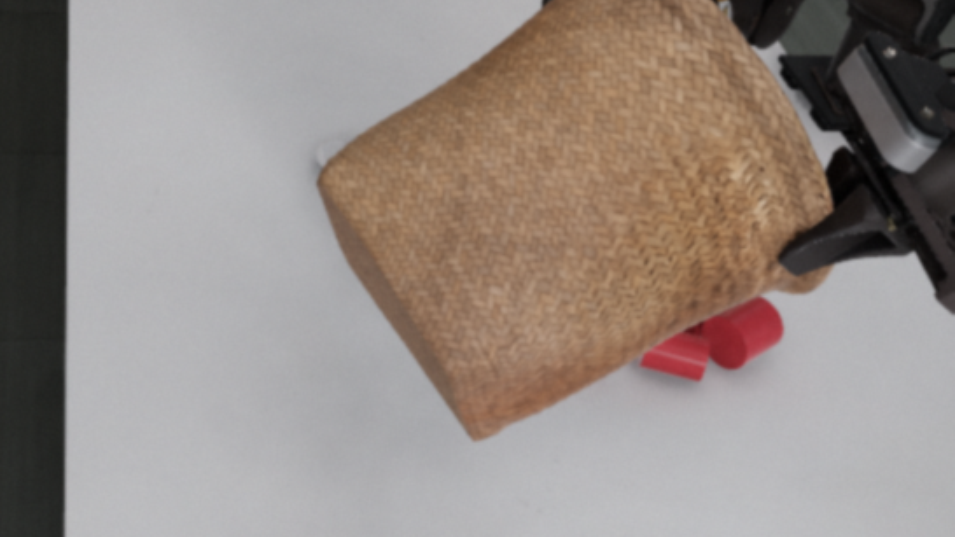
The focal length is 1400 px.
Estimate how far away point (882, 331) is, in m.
1.21
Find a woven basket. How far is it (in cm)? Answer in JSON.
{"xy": [663, 195], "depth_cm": 77.9}
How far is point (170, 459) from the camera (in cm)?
97.5
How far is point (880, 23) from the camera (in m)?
1.40
